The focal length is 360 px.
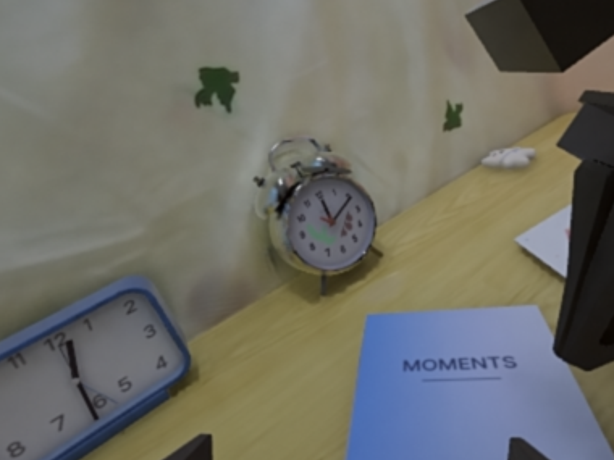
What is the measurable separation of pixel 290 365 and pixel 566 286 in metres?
0.24

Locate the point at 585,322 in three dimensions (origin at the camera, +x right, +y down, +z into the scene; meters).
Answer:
(0.106, 0.034, 0.123)

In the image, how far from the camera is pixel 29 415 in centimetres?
33.5

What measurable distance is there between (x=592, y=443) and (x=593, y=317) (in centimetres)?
7.7

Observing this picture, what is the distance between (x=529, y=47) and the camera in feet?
0.27

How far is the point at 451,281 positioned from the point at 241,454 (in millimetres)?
204

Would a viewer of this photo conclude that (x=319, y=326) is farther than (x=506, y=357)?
Yes

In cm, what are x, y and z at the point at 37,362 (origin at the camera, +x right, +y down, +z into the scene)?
(-18.6, 9.1, 33.0)

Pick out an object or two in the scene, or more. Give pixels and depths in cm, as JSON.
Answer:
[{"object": "silver twin bell alarm clock", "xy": [332, 213], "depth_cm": 38.1}]

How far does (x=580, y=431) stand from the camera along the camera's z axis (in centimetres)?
16.2

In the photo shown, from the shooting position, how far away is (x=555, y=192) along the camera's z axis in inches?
14.44

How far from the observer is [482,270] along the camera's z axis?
0.31 metres

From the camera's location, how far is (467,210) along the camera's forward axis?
417 mm

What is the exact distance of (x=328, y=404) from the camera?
0.895 ft

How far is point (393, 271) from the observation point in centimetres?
37.5

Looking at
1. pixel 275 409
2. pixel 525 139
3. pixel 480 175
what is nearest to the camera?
pixel 275 409

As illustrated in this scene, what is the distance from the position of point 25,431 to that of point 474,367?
0.33m

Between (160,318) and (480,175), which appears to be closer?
(160,318)
